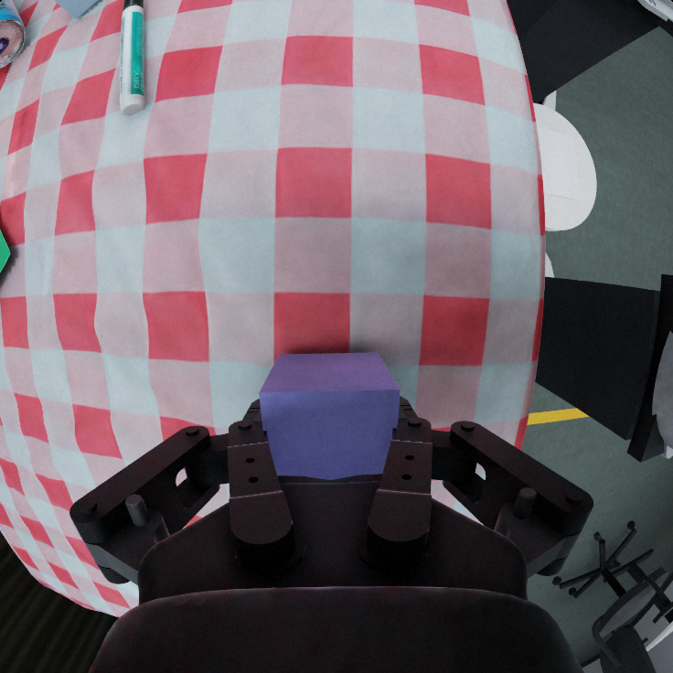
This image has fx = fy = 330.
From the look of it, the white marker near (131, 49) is 123 millimetres from the camera.
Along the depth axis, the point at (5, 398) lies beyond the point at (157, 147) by 36 millimetres.
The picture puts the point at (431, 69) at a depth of 147 millimetres.
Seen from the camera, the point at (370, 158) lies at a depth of 161 millimetres.
